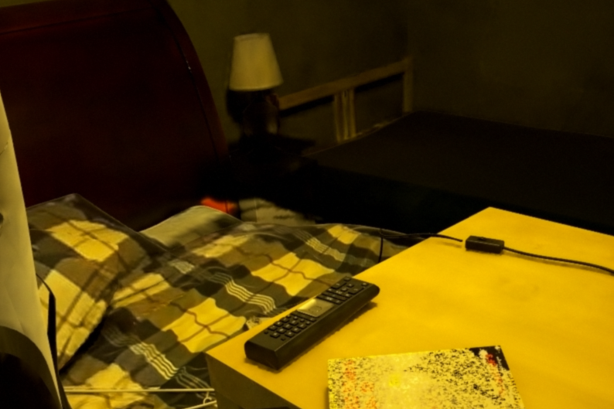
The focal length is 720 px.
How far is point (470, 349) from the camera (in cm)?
71.1
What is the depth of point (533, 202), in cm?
240.0
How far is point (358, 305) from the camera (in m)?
0.84
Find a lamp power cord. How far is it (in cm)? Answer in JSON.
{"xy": [481, 244], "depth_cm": 96.8}
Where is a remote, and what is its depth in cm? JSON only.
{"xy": [341, 295], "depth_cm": 84.3}
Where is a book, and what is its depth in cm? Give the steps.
Position in the image: (426, 386)
Edge pixels: (329, 405), (518, 389)
Apparent size = sqrt((518 - 329)^2 + (405 - 389)^2) = 190 px
Physical size ≈ 17.0 cm
Distance = focal length * physical size / apparent size = 720 * 17.0 / 190 = 64.4 cm
